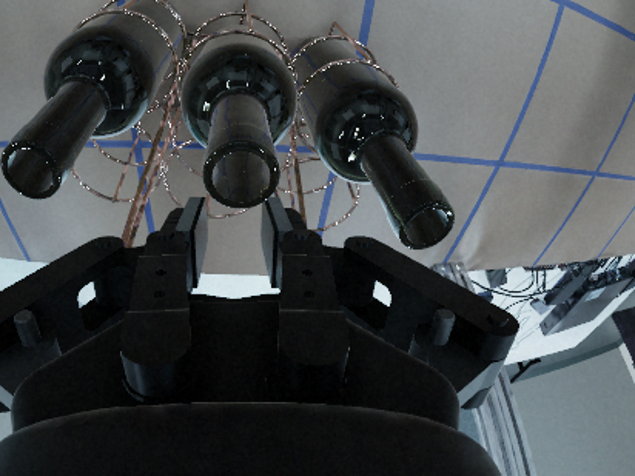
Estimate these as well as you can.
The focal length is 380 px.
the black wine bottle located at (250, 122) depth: 14.7cm.
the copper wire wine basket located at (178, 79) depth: 23.6cm.
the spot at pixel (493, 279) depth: 83.1cm.
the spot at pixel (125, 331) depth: 5.8cm.
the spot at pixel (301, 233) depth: 11.7cm.
